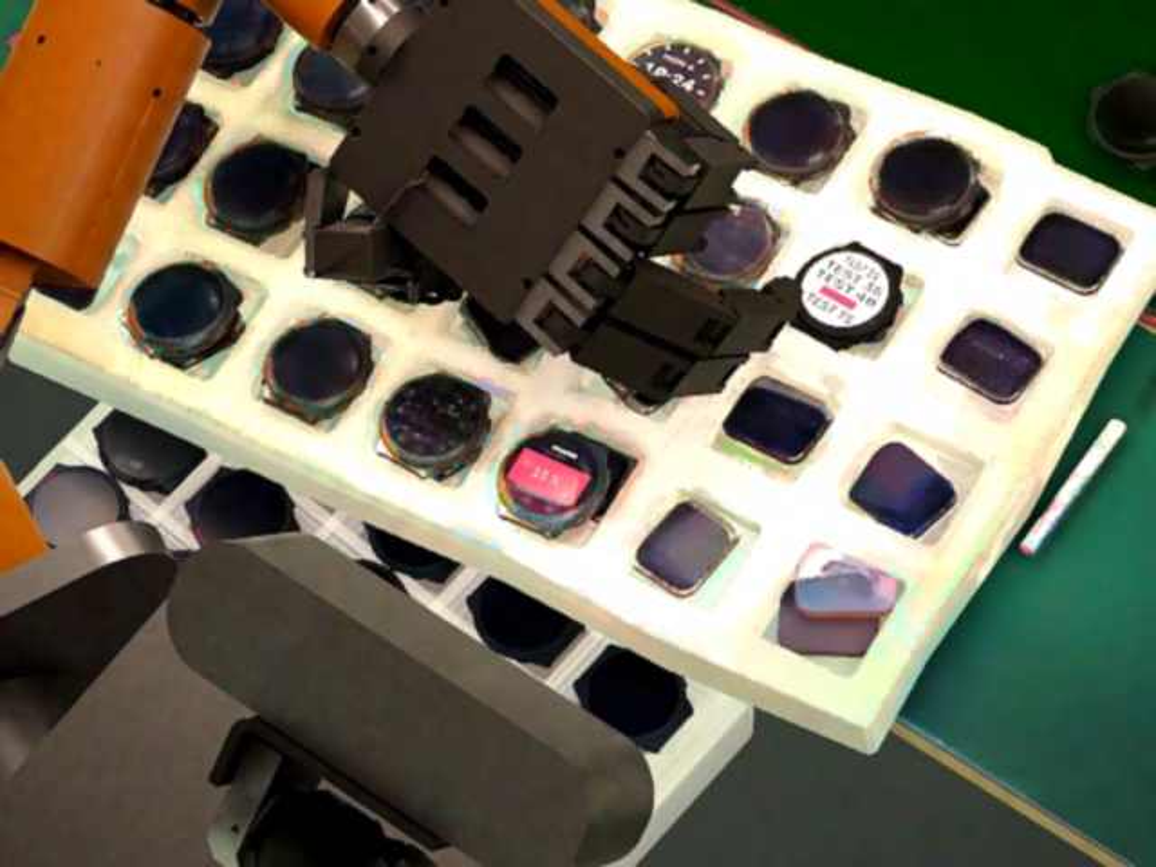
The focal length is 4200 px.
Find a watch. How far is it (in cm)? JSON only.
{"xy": [571, 468], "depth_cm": 204.0}
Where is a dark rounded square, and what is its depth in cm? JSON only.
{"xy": [674, 568], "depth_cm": 202.0}
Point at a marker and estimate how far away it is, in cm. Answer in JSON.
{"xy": [1079, 477], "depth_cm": 204.3}
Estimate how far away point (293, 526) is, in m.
2.190
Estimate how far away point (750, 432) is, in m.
2.050
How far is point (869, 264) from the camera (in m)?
2.074
